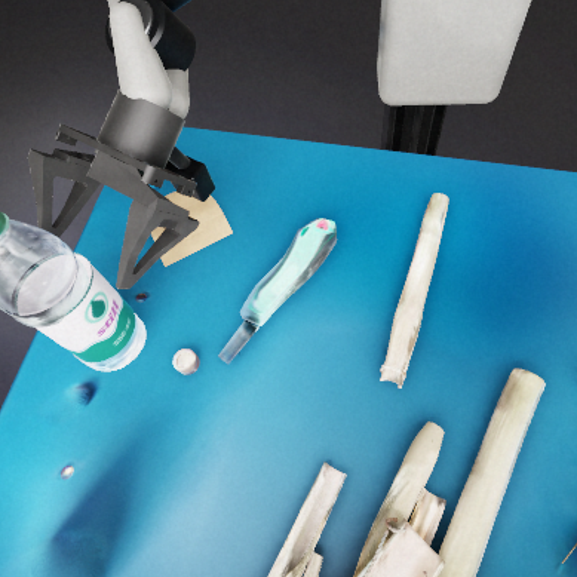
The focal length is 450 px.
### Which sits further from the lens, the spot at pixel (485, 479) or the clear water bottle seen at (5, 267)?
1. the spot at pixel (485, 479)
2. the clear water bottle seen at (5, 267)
1. the spot at pixel (485, 479)

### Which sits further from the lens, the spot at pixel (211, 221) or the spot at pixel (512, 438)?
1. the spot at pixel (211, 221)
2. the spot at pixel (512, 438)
1. the spot at pixel (211, 221)

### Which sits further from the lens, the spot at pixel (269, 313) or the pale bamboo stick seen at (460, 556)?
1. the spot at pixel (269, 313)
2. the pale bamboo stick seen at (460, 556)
1. the spot at pixel (269, 313)

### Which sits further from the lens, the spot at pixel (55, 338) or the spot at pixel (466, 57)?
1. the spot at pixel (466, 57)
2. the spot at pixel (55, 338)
1. the spot at pixel (466, 57)

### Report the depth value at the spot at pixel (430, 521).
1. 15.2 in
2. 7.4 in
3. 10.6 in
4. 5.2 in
1. 15.2 in

